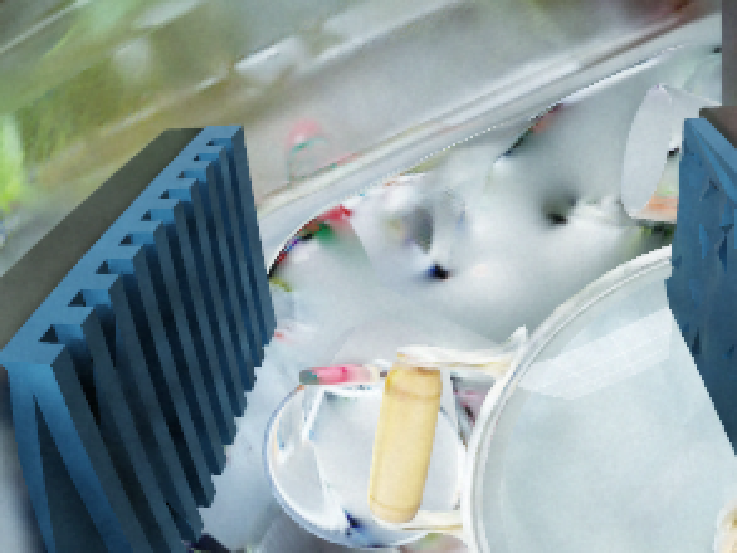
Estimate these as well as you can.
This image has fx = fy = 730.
What's the as-the-crow-flies distance from the spot at (703, 307) to the spot at (325, 426), in cm? Round it. Approx. 36 cm.
Give me the depth of the spot at (325, 426). Report lengths in cm. Round it. Approx. 41 cm.
Can you tell how far the spot at (149, 305) is from the camera, in cm? Round it. Approx. 5 cm.
I need to know if the spot at (277, 461) is closer than 70 cm to the camera. Answer yes or no. Yes.
